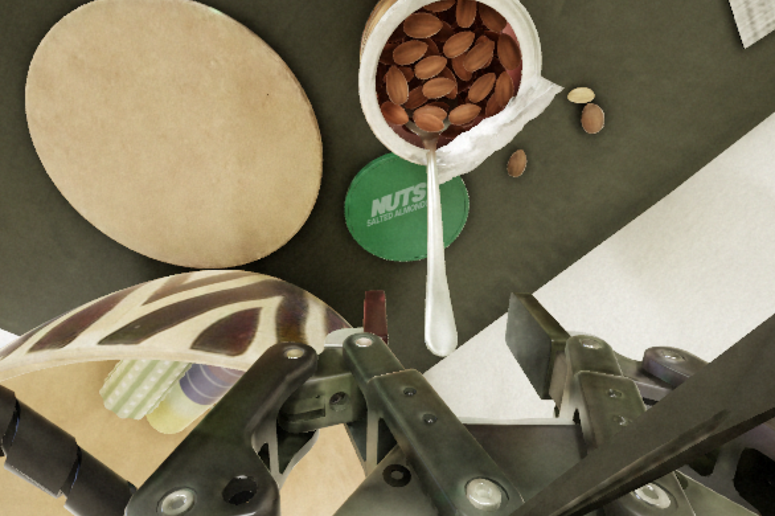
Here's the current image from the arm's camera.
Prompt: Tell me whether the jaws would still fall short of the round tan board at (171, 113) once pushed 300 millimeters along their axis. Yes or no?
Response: no

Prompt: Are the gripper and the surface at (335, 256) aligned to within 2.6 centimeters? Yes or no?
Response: no

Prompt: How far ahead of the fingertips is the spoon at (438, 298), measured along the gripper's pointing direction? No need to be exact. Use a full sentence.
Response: Along the tool axis, the spoon at (438, 298) sits beyond the tool tip by 4 centimeters.

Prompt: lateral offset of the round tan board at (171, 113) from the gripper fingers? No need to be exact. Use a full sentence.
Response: To line the gripper up with the round tan board at (171, 113), it needs to move 15 centimeters to the left.

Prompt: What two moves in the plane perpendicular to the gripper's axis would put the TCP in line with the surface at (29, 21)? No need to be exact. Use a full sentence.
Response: Aligning the claw with the surface at (29, 21) in the gripper's own frame takes 22 centimeters to the left and 12 centimeters up.

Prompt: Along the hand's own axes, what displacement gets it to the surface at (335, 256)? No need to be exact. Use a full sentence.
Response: The fingertips will meet the surface at (335, 256) after a gripper-frame move of 5 centimeters to the left, 3 centimeters down and 17 centimeters forward.

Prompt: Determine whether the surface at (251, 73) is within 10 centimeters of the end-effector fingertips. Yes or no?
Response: no

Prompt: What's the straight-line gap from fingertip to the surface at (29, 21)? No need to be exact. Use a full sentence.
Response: The straight-line distance between the gripper tips and the surface at (29, 21) is 28 centimeters.

